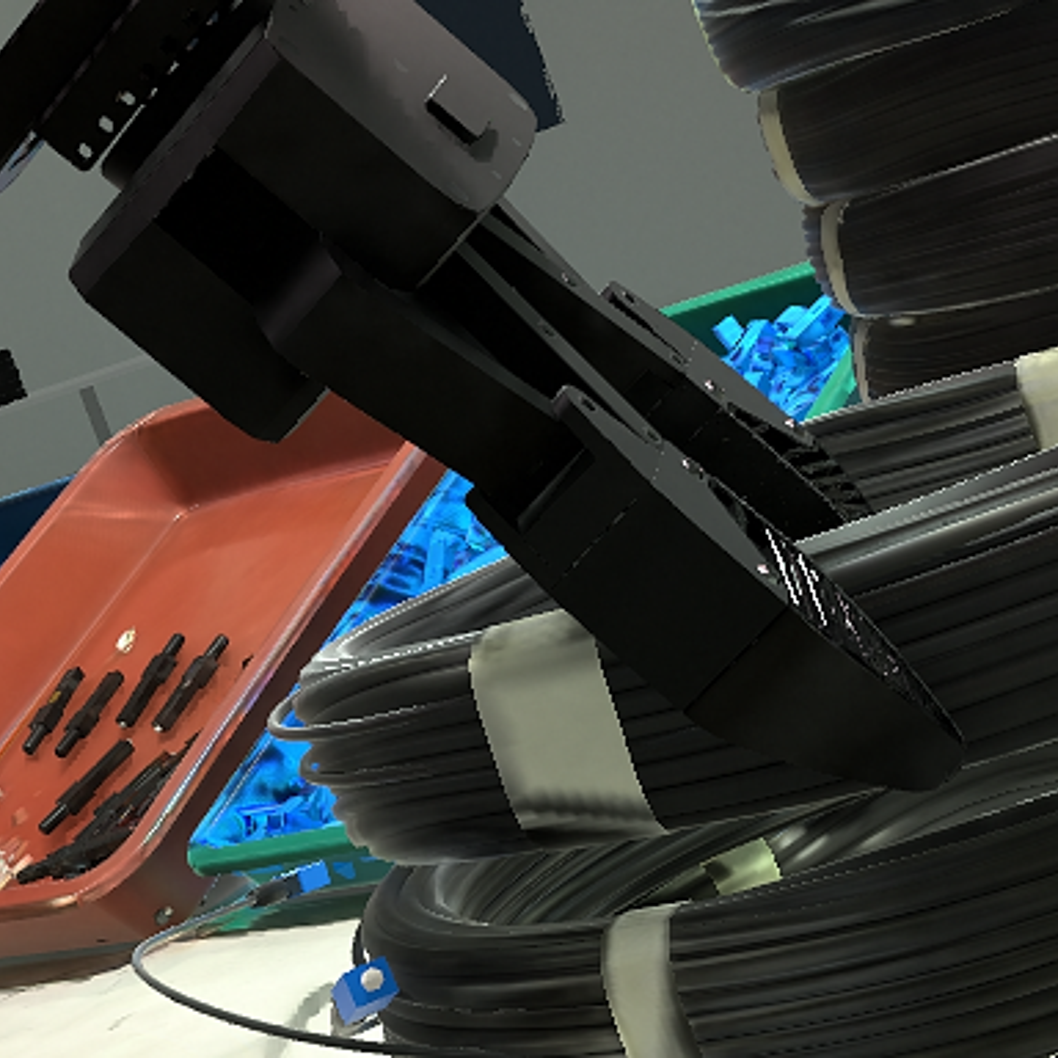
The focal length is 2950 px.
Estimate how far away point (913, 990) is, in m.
0.52
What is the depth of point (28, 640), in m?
1.39
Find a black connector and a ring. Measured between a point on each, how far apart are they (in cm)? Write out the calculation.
Black connector: pixel (70, 800), depth ≈ 125.4 cm
Ring: pixel (1037, 205), depth ≈ 73.6 cm
Offset in the image plane ≈ 38.8 cm
Depth offset = 125.4 − 73.6 = 51.8 cm
Distance = √(offset in the image plane² + depth offset²) = √(38.8² + 51.8²) = 64.7 cm
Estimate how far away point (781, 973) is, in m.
0.53
